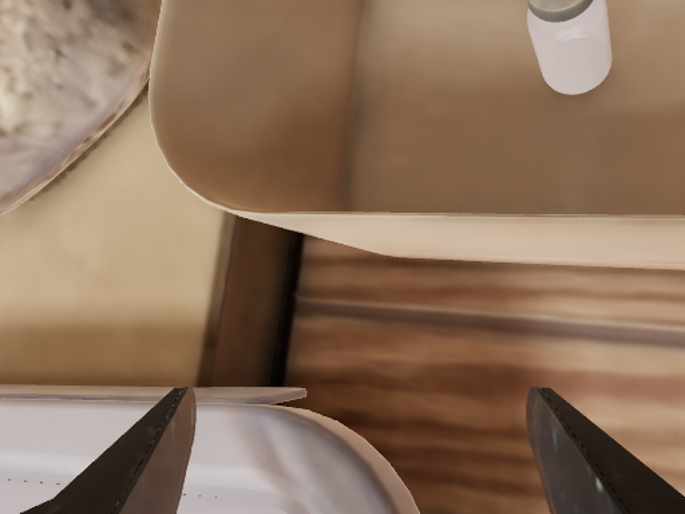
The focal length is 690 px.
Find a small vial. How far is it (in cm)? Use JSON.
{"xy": [562, 31], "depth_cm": 20.2}
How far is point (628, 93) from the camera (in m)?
0.233
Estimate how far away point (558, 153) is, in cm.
23.8
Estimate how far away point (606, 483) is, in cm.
6.7
